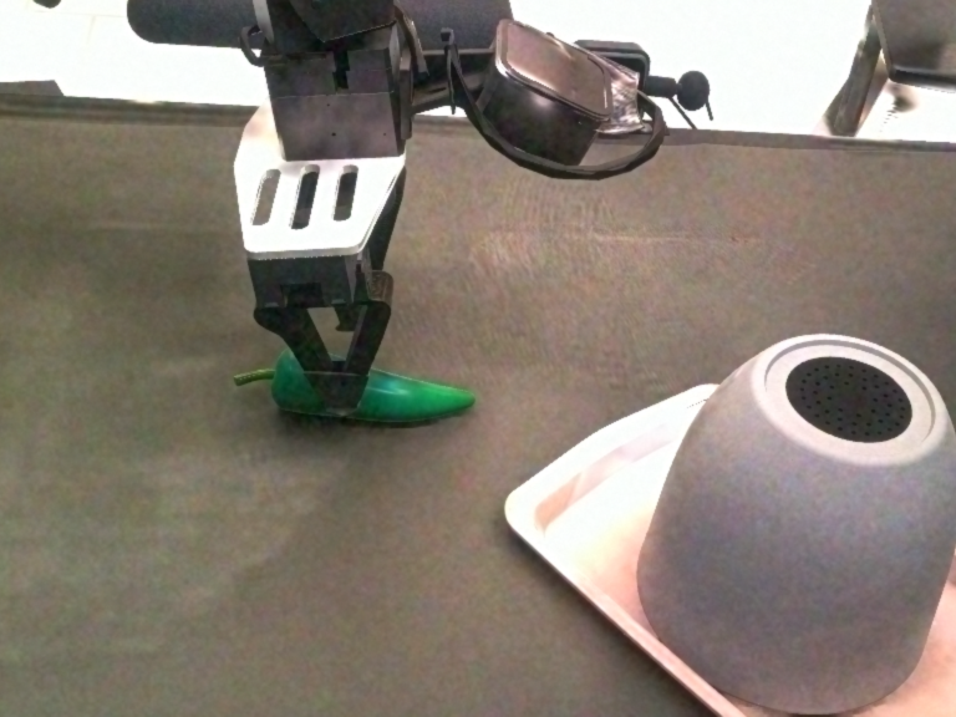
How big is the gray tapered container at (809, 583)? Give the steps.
Physical size ≈ 14.7 cm
Opposite edges: (748, 701), (868, 341)
Size in the image = √((868 − 748)² + (701 − 341)²) = 379 px
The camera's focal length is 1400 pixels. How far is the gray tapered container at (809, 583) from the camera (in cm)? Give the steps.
Distance from the camera = focal length × physical size ÷ size in the image = 1400 × 14.7 ÷ 379 = 54.3 cm
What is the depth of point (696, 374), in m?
0.700
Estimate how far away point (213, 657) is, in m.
0.526
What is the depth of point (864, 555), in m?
0.498
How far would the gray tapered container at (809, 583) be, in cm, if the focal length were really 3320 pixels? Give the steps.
Distance from the camera = focal length × physical size ÷ size in the image = 3320 × 14.7 ÷ 379 = 128.8 cm
